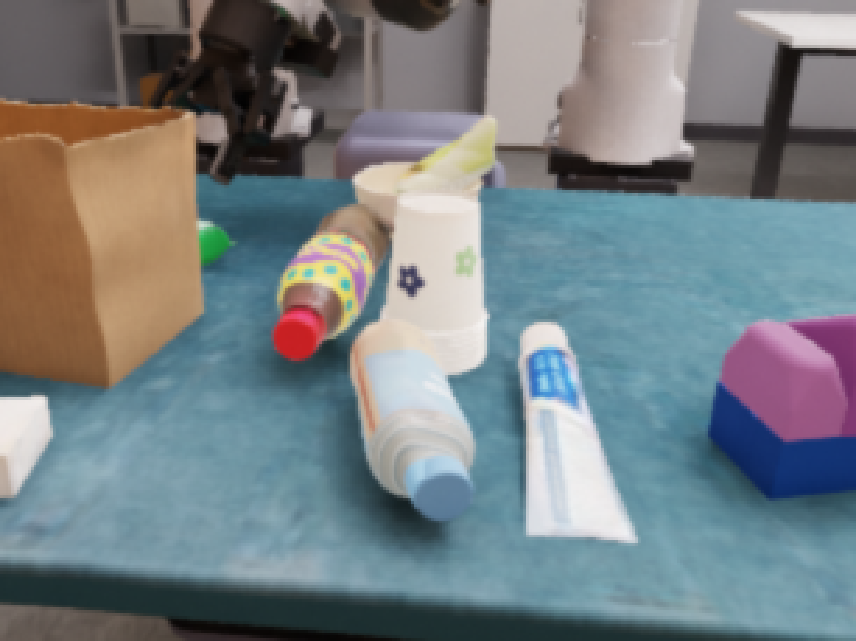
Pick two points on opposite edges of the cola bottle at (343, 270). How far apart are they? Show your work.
Real span ≈ 5.7 cm
Edges: (302, 247), (370, 285)
Span in the image = √((370 − 302)² + (285 − 247)²) = 78 px
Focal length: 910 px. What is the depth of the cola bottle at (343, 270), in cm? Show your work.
Distance = focal length × real span / span in the image = 910 × 5.7 / 78 = 66.5 cm
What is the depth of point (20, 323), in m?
0.605
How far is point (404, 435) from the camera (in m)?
0.466
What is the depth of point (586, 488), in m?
0.496
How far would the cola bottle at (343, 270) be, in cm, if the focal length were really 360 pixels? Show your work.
Distance = focal length × real span / span in the image = 360 × 5.7 / 78 = 26.3 cm
